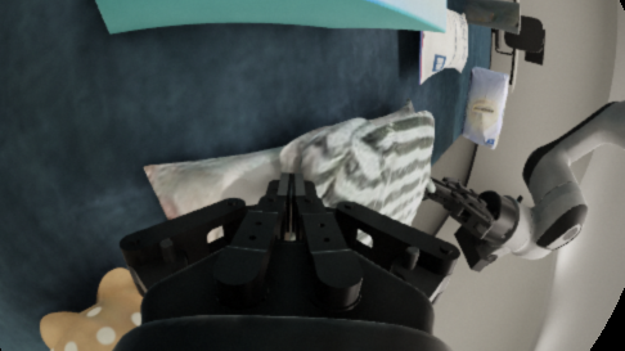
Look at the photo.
Query: Determine whether the white packet at 445,52 is within 0.3 meters of the end-effector fingertips.
Result: Yes
Query: sideways + vertical offset from gripper axis to the spot at pixel 296,99
Result: 0.00 meters to the right / 0.05 meters up
Query: How far is it, along the gripper's heading, from the fingertips to the spot at pixel 296,99?
Result: Approximately 0.05 meters
